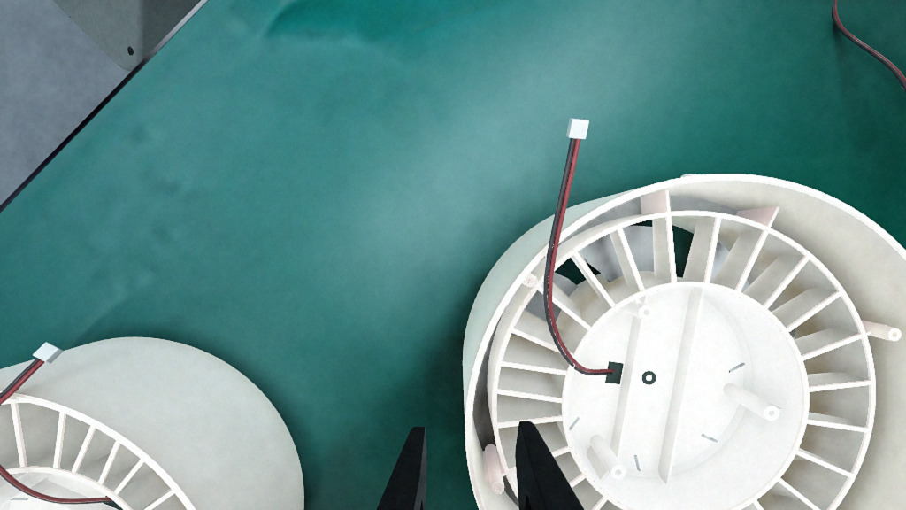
In the photo, the small wired component at [899, 77] is found to the right of the gripper.
The fingertips lie closer to one of pixel [295, 288] and pixel [856, 135]: pixel [295, 288].
Compared with the fingertips, pixel [688, 294] sits off to the side by 8 centimetres to the right.
Along the gripper's pointing direction, the small wired component at [899, 77] lies ahead of the fingertips by 10 centimetres.
Ignoring sideways offset, pixel [688, 294] is ahead of the fingertips along the gripper's pointing direction by 6 centimetres.
